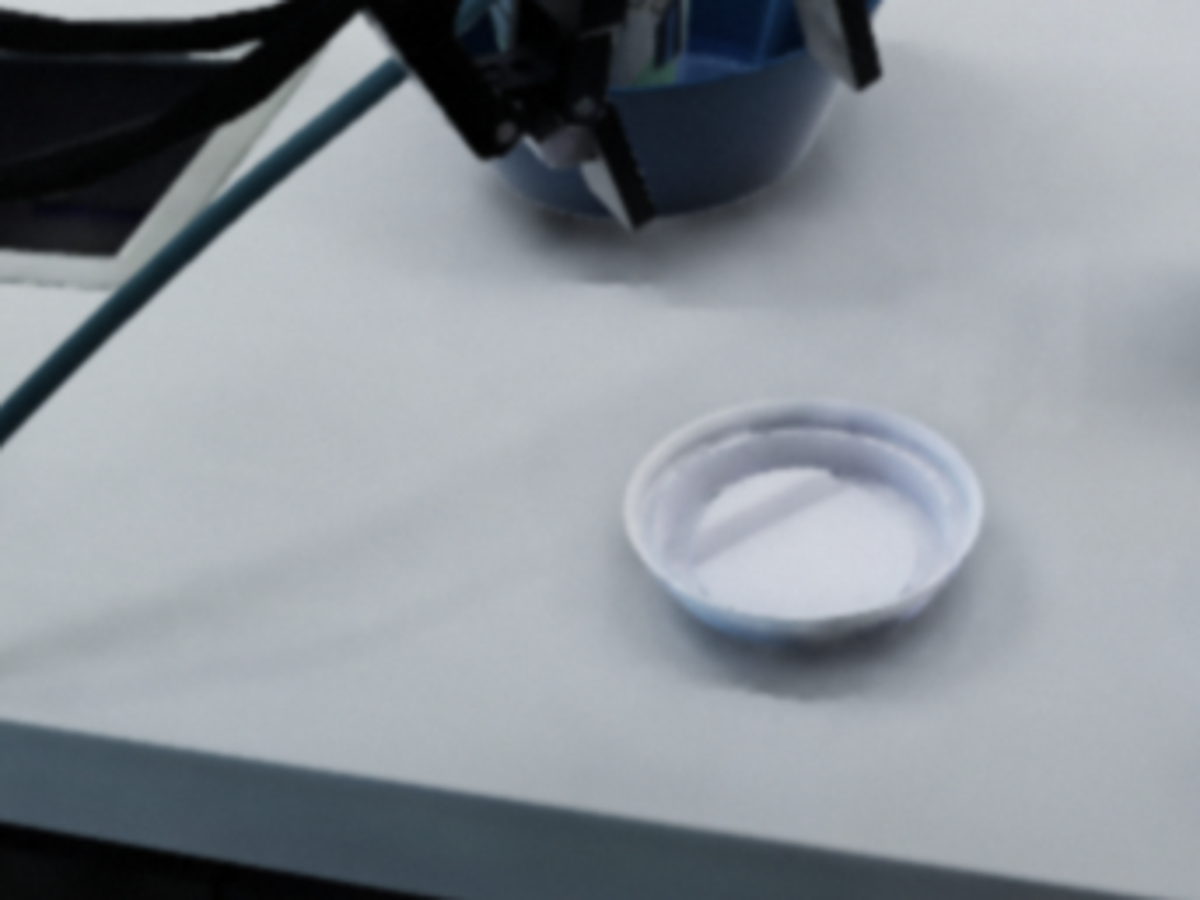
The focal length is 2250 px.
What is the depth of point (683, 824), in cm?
53.0
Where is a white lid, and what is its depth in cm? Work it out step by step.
Location: (872, 534)
Opposite edges: (627, 523), (978, 523)
Size in the image = 978 - 627 = 351 px
True size ≈ 9.2 cm
Depth = focal length · true size / size in the image = 2250 · 9.2 / 351 = 59.0 cm
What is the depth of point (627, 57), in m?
0.778
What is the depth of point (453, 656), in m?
0.592
